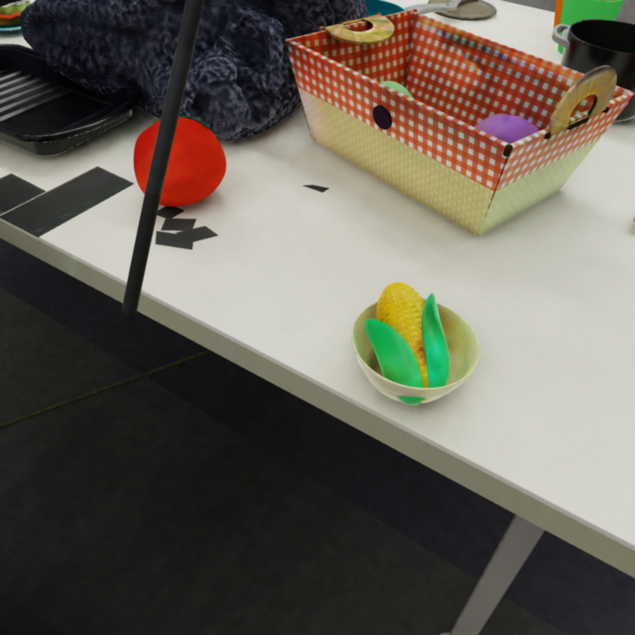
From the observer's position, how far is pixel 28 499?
1.170m

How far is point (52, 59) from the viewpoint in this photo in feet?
2.133

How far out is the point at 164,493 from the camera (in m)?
1.193

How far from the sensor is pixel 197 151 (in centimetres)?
49.5

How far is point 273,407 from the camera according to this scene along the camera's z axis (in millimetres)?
1362

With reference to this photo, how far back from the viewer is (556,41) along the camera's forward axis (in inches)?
27.71

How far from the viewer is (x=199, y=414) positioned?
4.385 feet

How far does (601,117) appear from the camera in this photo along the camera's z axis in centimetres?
51.8

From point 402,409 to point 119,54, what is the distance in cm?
47.8

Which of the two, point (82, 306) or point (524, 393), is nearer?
point (524, 393)

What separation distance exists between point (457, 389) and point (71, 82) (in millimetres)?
568

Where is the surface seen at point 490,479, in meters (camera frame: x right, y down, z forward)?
(0.104, 0.097, 0.363)

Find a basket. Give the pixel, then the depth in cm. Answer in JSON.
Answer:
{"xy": [399, 129], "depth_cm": 52.6}

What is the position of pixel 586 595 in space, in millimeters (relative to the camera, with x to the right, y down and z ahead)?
(484, 501, 1090)

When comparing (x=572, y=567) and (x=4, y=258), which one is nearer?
(x=572, y=567)

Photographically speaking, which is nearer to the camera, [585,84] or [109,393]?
[585,84]

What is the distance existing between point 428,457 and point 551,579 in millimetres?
897

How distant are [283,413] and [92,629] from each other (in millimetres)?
547

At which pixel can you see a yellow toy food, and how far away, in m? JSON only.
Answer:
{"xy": [407, 356], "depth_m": 0.364}
